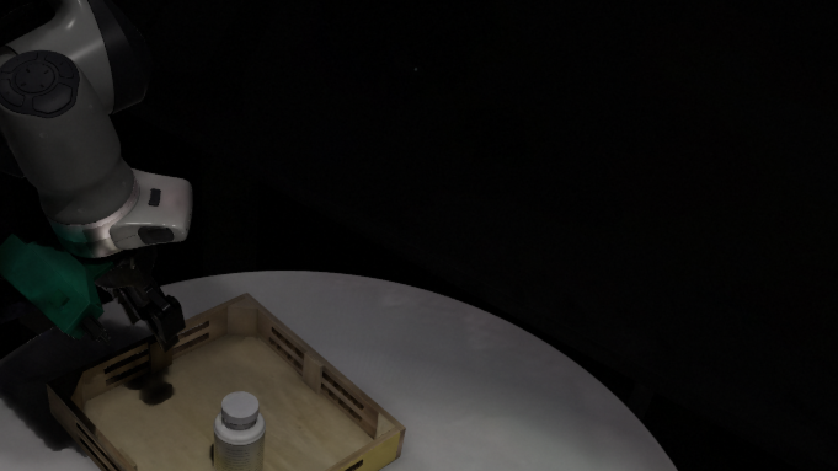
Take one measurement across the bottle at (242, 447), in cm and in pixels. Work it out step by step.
True span ≈ 5.4 cm
Endpoints: (214, 446), (264, 448)
Span in pixels = sqrt((264 - 214)^2 + (448 - 446)^2) = 50 px
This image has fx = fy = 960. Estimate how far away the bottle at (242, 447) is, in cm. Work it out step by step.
Depth = focal length * true span / span in pixels = 960 * 5.4 / 50 = 103.7 cm
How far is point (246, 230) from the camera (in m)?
2.249
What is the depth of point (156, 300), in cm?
95.8
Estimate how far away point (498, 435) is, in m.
1.173
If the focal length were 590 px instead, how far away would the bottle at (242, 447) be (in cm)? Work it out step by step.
Depth = focal length * true span / span in pixels = 590 * 5.4 / 50 = 63.7 cm
